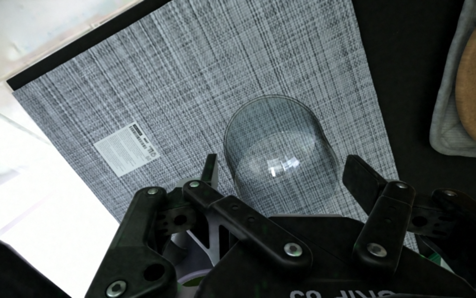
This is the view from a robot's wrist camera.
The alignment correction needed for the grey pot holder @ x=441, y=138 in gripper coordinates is 185 millimetres right and 14 millimetres down.
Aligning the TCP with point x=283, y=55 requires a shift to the right.
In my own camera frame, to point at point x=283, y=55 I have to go up.
